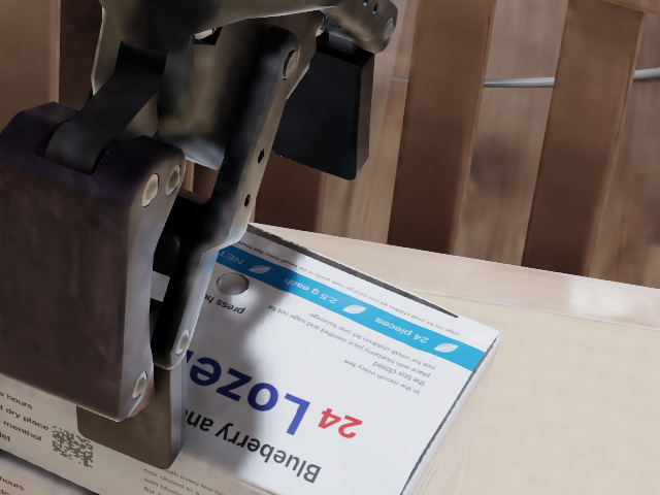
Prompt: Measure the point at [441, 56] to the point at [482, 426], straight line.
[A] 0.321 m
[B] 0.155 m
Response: B

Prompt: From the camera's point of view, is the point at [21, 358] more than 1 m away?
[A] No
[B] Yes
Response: A

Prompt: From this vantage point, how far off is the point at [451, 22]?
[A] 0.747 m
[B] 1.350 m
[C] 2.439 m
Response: A

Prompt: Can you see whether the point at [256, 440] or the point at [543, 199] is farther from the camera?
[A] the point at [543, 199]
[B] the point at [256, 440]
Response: A

